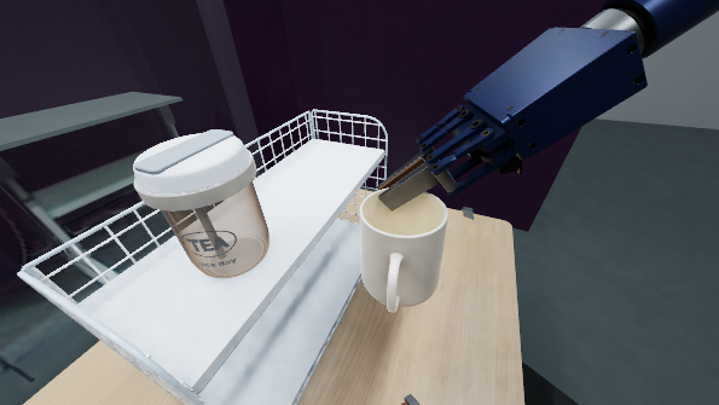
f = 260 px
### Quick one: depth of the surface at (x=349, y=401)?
32.5 cm.

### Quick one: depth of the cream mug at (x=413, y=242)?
20.3 cm.

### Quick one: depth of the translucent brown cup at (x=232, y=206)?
19.4 cm.

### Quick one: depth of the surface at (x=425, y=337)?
38.9 cm.

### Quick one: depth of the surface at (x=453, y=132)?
23.6 cm.

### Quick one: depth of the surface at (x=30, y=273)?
18.7 cm.

